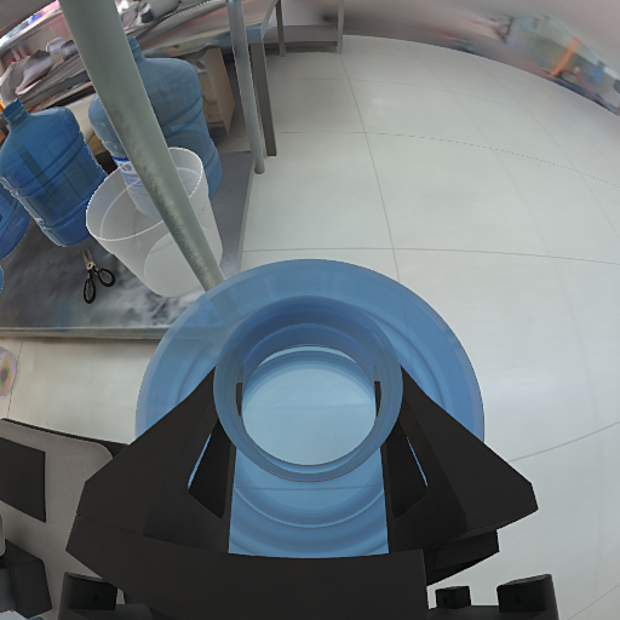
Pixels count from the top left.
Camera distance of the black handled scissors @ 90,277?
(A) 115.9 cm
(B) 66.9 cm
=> (B)
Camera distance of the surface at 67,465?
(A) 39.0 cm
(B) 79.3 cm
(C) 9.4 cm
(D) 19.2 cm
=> (A)
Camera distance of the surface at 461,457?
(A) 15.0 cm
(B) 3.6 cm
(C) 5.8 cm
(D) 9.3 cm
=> (C)
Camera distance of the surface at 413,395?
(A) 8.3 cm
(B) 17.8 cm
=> (A)
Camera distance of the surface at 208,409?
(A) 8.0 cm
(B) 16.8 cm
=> (A)
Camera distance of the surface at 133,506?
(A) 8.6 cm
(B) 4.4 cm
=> (B)
